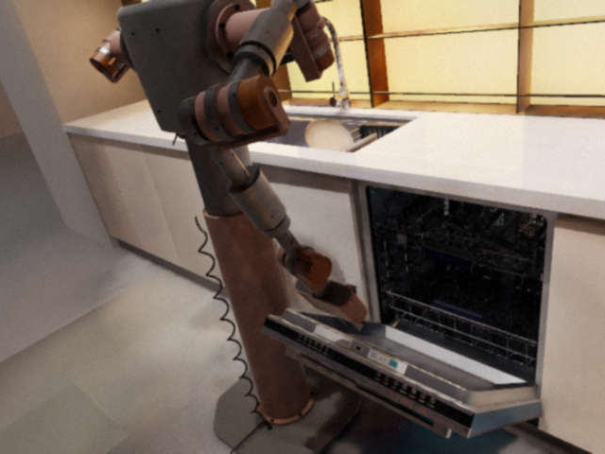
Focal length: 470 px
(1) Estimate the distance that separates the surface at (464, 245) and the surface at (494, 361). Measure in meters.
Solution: 0.41
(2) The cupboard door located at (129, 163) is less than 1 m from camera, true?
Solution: no
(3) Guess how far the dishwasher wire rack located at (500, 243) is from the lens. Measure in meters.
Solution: 1.45
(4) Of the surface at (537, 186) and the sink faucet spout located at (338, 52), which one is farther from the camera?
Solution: sink faucet spout located at (338, 52)
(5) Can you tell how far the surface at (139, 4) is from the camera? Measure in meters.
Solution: 1.06
